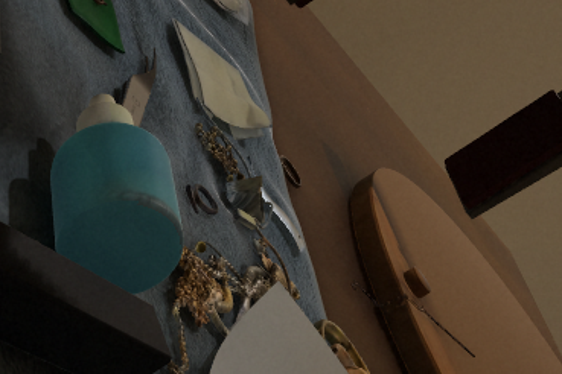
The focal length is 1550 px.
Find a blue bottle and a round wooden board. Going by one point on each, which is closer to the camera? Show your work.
Blue bottle: at (95, 209), depth ~ 41.8 cm
Round wooden board: at (491, 327), depth ~ 91.0 cm
Compare the depths: 41.8 < 91.0
Closer to the camera: blue bottle
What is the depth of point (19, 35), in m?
0.516
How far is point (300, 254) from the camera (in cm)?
67.1
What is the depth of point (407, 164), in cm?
110.4
